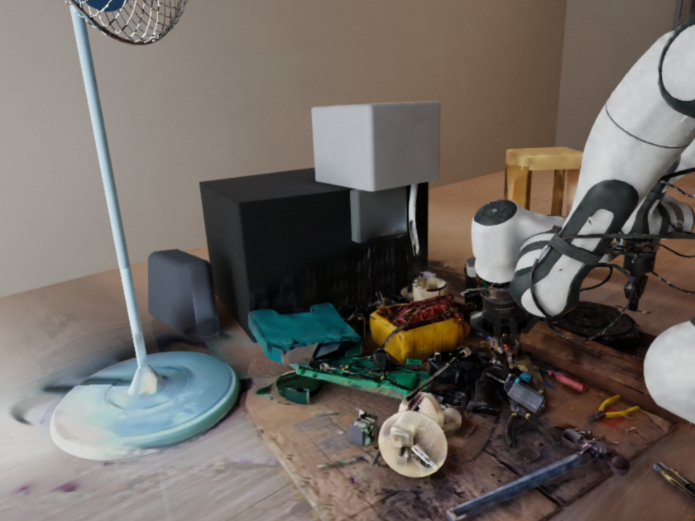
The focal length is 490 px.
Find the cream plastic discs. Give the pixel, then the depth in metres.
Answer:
(405, 441), 0.869 metres

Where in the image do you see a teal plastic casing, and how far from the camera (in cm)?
(297, 346), 116.8 cm

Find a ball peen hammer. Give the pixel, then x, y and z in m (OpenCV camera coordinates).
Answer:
(601, 455), at (0.440, 0.338, 0.867)

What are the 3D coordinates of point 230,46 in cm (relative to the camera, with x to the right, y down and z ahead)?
(-56.0, -102.1, 231.1)

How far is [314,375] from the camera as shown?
1.08 m

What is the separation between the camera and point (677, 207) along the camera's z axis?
4.087 feet

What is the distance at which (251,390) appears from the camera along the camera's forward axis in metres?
1.17

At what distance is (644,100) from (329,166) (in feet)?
3.31

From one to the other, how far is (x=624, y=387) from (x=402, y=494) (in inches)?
21.99

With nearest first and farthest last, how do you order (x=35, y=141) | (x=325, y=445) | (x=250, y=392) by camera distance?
(x=325, y=445) < (x=250, y=392) < (x=35, y=141)

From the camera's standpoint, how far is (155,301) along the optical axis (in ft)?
5.01

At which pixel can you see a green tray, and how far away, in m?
[402,394], 0.991 m

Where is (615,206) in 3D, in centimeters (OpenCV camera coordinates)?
(33.8, -6.9, 62.9)

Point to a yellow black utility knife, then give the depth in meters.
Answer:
(687, 489), 0.826 meters

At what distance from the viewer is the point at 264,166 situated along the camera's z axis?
257.9 cm

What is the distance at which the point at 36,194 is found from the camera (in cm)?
186.4

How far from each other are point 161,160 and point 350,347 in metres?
1.45

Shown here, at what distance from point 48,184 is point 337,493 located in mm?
1701

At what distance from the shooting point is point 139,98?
6.770 feet

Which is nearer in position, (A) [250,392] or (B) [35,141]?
(A) [250,392]

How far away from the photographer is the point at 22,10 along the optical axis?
1719mm
